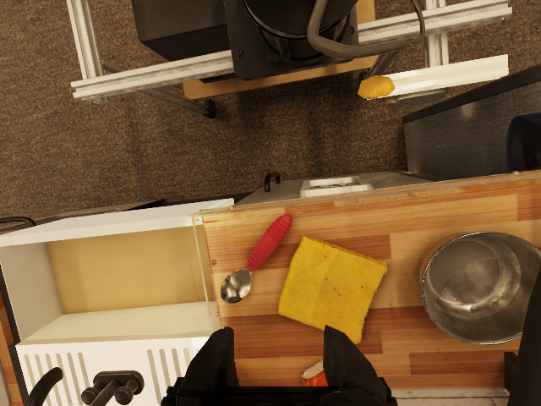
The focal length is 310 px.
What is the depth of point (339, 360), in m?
0.14
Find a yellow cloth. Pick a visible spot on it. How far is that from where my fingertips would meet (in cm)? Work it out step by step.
Where the fingertips would meet: at (278, 349), depth ≈ 17.6 cm
Yellow cloth: at (331, 269), depth ≈ 35.3 cm
Forward = object depth − fingertip depth = 35.3 − 17.6 = 17.7 cm
Right of the fingertips ≈ 6.6 cm
Down from the fingertips ≈ -0.8 cm
Straight-line distance = √(forward² + right² + down²) = √(17.7² + 6.6² + (-0.8)²) = 18.9 cm
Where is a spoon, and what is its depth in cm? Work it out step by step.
Location: (238, 280)
Opposite edges: (224, 300), (292, 219)
Size in the image = √((292 − 224)² + (300 − 219)²) = 106 px
Actual size ≈ 13.4 cm
Distance = focal length × actual size ÷ size in the image = 310 × 13.4 ÷ 106 = 39.2 cm
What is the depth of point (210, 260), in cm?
38.8
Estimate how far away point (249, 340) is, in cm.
39.8
